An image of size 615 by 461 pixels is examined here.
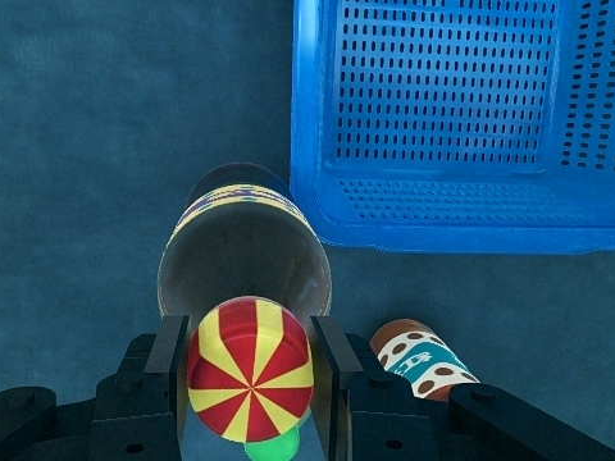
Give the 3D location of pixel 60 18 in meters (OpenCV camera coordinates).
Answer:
(-0.185, -0.159, 0.442)

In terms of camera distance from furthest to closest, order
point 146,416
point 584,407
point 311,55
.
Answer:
point 584,407
point 311,55
point 146,416

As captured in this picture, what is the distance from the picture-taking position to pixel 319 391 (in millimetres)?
139

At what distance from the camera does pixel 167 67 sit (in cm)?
46.0

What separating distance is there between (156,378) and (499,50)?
0.448 metres

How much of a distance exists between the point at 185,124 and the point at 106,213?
0.095 m

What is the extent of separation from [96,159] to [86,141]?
0.016 m

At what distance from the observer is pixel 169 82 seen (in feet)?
1.516

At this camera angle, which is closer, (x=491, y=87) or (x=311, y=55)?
(x=311, y=55)

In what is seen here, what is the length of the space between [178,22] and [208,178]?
0.191 meters

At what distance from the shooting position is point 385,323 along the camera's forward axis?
20.74 inches

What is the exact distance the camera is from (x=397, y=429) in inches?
3.56

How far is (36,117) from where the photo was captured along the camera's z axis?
1.490 feet

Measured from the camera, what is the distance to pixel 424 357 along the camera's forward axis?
441 millimetres

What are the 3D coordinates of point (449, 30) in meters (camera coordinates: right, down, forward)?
(0.112, -0.159, 0.482)

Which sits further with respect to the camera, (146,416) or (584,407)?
(584,407)

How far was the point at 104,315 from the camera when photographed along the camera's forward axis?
493mm
